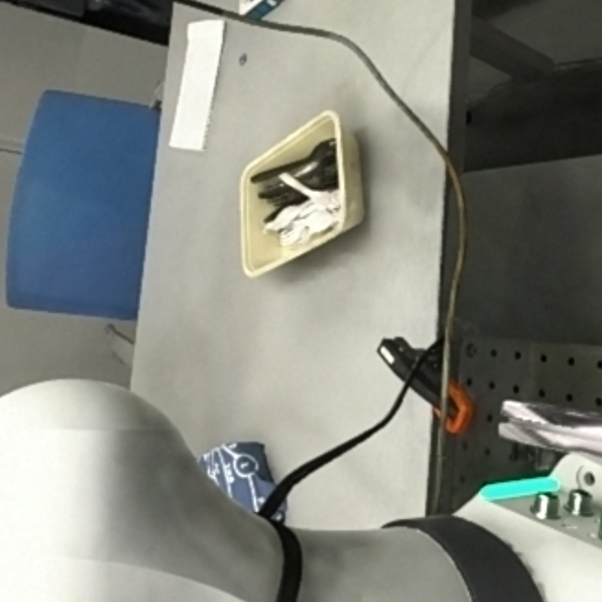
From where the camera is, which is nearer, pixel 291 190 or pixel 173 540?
pixel 173 540

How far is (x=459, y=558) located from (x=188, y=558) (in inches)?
6.39

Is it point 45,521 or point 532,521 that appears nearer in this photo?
point 45,521

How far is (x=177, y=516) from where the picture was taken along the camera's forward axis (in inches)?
13.98

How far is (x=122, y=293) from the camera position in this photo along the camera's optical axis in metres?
1.744

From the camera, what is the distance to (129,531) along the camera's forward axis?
33.9 centimetres

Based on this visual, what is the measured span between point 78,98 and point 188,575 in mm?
1420

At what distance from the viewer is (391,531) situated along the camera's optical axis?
466 millimetres

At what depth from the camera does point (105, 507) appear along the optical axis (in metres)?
0.336

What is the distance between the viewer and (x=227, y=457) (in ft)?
3.456

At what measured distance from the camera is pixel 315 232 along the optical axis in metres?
1.022

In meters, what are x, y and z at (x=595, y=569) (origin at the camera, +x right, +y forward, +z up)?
(0.153, 0.444, -0.138)

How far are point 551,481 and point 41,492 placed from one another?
1.130 ft

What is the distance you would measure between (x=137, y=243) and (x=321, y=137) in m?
0.841

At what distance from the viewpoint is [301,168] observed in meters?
1.048

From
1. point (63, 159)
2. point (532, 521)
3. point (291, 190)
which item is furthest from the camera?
point (63, 159)

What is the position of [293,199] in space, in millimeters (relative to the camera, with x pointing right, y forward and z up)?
(-9, 1033, 127)
